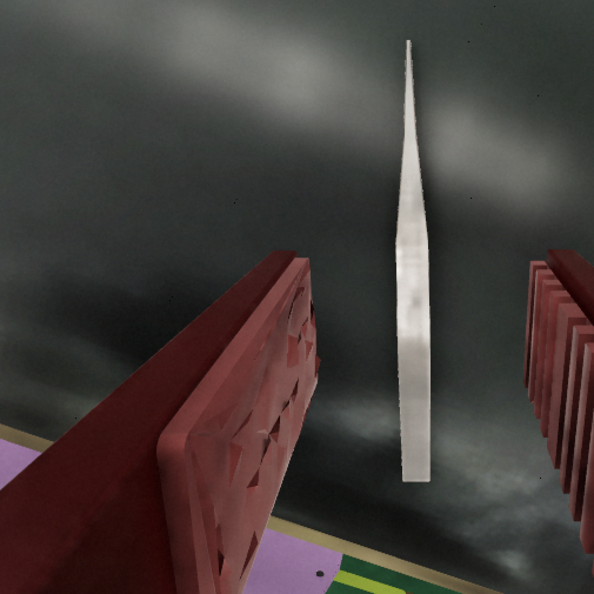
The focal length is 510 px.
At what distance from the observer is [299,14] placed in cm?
11.8

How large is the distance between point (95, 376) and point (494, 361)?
11.7 centimetres

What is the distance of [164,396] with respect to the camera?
0.144ft

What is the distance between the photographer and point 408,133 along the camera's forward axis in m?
0.119

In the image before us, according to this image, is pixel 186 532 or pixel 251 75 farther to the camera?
pixel 251 75

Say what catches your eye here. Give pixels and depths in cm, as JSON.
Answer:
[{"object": "steel tweezers", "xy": [411, 295], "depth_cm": 13.4}]

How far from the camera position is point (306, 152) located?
0.426ft

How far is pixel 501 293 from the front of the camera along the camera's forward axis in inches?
5.17

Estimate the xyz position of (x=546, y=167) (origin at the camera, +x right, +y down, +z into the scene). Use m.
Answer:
(0.063, -0.033, 0.117)

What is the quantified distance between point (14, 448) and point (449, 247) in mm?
823

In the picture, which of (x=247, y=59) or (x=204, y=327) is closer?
(x=204, y=327)

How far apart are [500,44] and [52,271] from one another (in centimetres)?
13.3

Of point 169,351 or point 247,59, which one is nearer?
point 169,351

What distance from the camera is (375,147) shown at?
0.125 m

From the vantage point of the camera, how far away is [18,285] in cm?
16.3

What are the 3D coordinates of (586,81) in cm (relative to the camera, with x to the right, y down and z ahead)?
(6.9, -5.2, 10.7)

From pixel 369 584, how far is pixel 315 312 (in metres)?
1.262

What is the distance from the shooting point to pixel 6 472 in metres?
0.836
